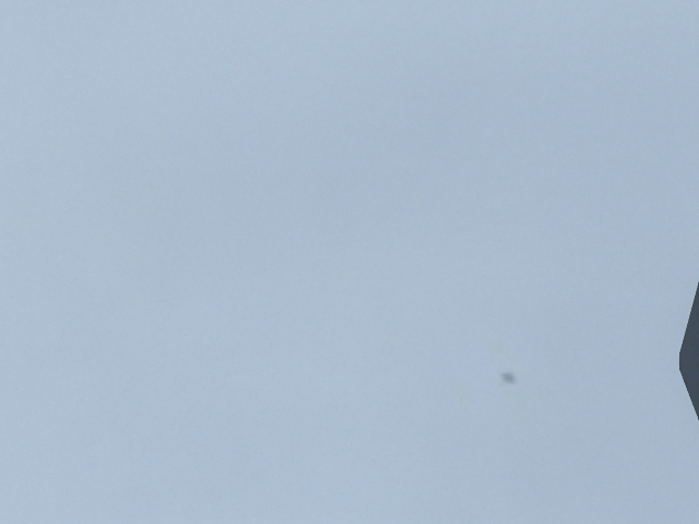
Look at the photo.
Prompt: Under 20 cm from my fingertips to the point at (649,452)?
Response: Yes.

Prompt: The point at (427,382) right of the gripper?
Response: Yes.

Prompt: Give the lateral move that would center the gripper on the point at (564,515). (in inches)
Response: Looks like 2 in to the right.

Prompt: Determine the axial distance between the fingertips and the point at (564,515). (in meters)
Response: 0.05 m from the fingertips.

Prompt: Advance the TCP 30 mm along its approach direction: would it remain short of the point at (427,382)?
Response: Yes.

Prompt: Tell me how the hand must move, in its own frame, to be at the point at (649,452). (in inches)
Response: In the end effector's own frame, reaching the point at (649,452) takes a move of 3 in to the right, 3 in down and 2 in forward.

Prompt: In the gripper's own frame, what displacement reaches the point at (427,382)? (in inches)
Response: Shift 1 in to the right, 3 in down and 3 in forward.

